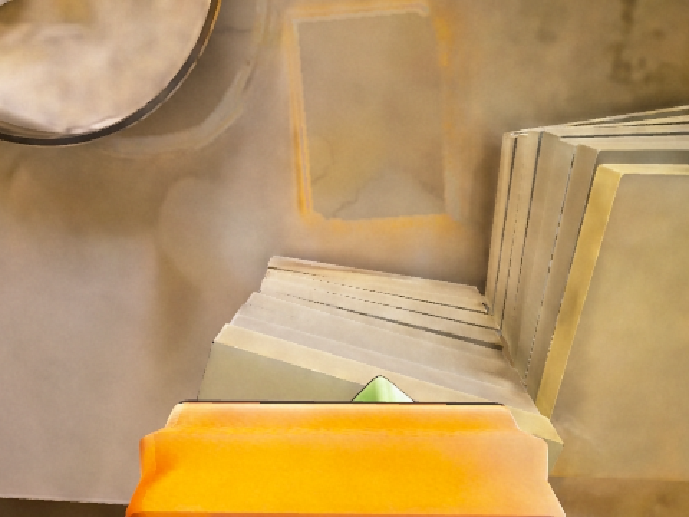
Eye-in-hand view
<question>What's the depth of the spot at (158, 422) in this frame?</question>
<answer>Somewhere near 33.2 centimeters.</answer>
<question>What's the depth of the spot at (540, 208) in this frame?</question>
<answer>Somewhere near 23.6 centimeters.</answer>
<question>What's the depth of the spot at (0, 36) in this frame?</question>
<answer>Somewhere near 25.8 centimeters.</answer>
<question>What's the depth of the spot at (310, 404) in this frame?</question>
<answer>Somewhere near 11.2 centimeters.</answer>
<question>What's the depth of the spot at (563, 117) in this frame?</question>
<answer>Somewhere near 28.9 centimeters.</answer>
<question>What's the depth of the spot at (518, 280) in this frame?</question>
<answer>Somewhere near 25.5 centimeters.</answer>
